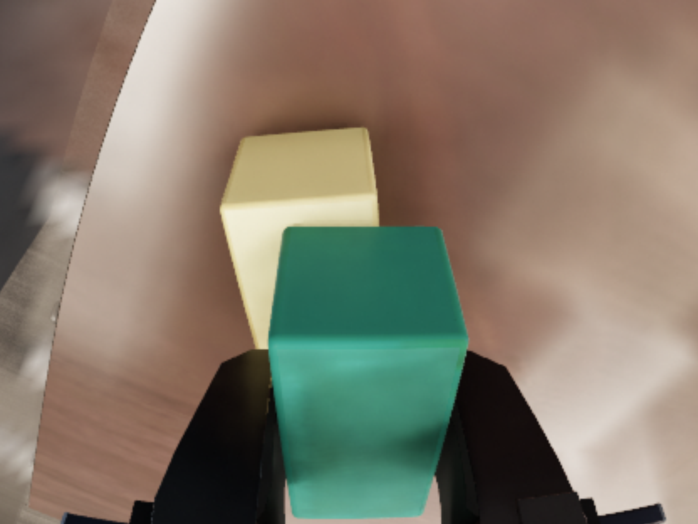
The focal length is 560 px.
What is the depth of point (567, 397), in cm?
17.6
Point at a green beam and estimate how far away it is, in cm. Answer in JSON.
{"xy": [356, 377], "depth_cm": 8.0}
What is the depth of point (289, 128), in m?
0.121
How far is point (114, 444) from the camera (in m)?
0.192
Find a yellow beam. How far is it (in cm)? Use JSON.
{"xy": [255, 204], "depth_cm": 9.8}
